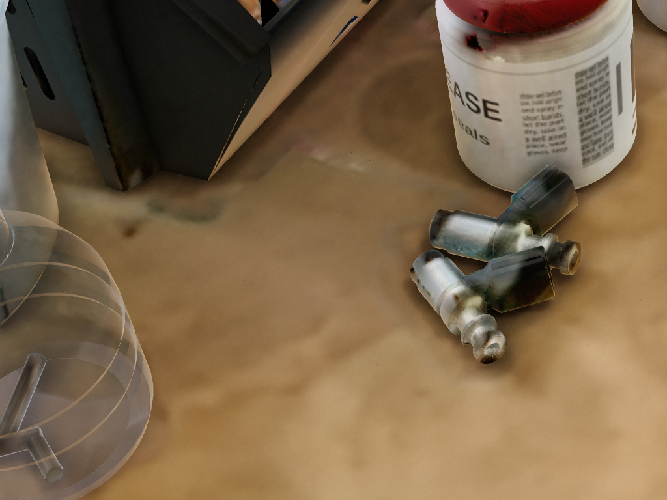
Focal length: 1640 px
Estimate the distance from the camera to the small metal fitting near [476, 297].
Roughly 43.2 cm
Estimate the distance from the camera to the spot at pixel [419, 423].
Roughly 42.0 cm
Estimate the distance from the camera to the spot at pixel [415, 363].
Roughly 43.5 cm
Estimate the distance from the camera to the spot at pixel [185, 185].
Roughly 50.3 cm
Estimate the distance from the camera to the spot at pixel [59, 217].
Roughly 50.3 cm
